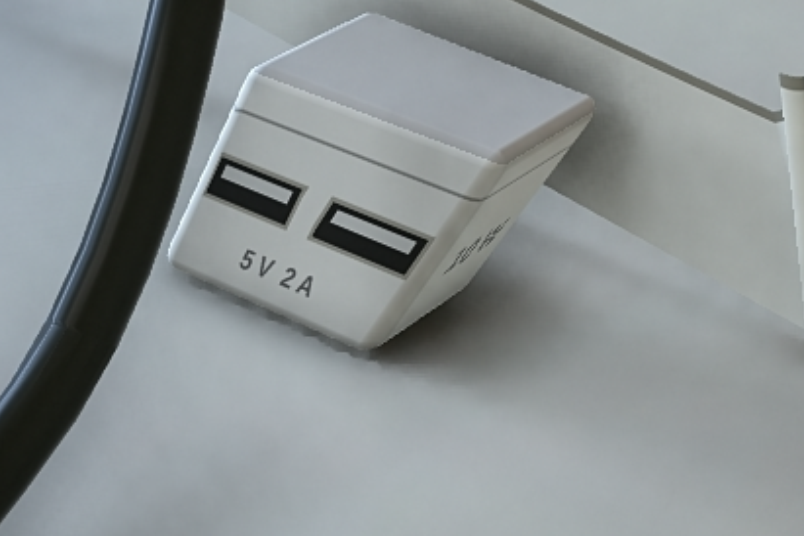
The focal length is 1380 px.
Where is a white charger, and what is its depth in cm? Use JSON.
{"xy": [357, 149], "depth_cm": 15.7}
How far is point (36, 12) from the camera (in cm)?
22.3
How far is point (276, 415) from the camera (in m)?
0.152
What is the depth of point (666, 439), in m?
0.156
